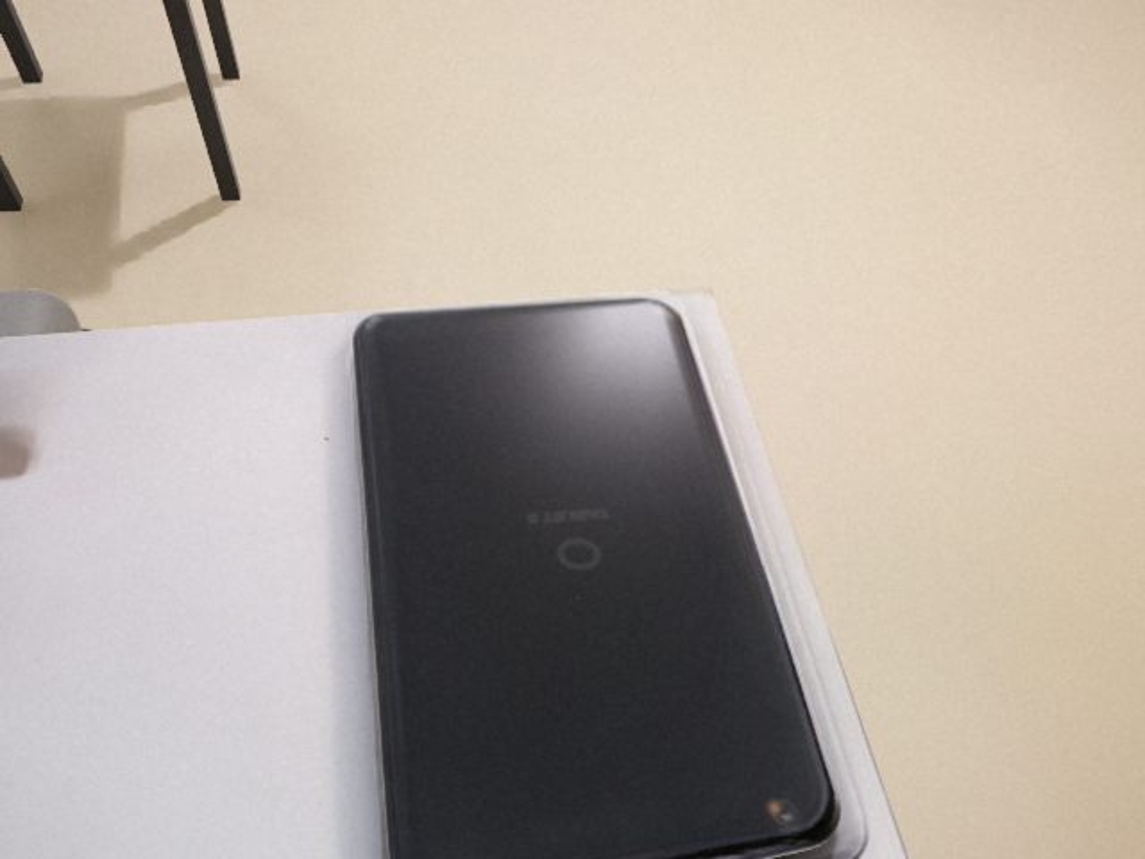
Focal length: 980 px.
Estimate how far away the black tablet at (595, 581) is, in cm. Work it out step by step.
True size ≈ 13.1 cm
Edge pixels: (370, 597), (768, 570)
Size in the image = √((768 - 370)² + (597 - 570)²) = 399 px
Distance = focal length · true size / size in the image = 980 · 13.1 / 399 = 32.2 cm
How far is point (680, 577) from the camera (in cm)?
32.9
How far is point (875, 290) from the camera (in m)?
1.495
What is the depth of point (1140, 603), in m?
1.246
